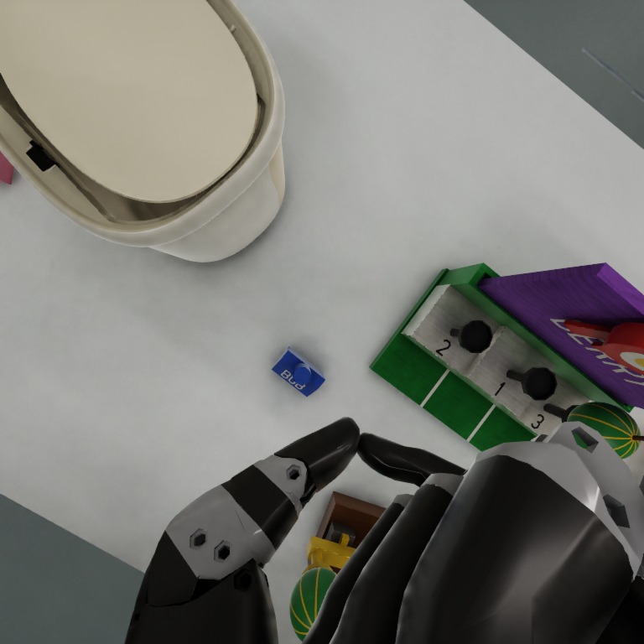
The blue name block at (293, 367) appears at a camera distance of 25.9 cm.
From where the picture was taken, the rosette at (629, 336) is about 14.4 cm away.
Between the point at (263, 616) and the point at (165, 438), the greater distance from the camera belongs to the point at (165, 438).
